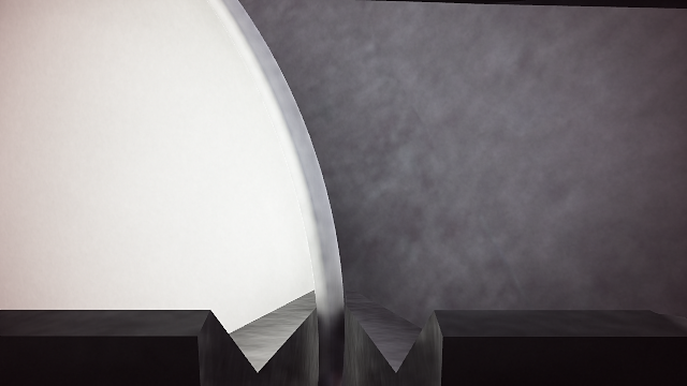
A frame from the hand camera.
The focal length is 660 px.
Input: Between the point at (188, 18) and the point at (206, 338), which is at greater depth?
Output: The point at (188, 18)
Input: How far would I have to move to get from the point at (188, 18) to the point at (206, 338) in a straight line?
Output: 4.2 in
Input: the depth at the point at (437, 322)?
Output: 2.5 in
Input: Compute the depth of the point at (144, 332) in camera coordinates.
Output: 2.4 in
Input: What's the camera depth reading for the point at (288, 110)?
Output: 4.7 in
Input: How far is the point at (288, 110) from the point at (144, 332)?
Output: 2.6 in
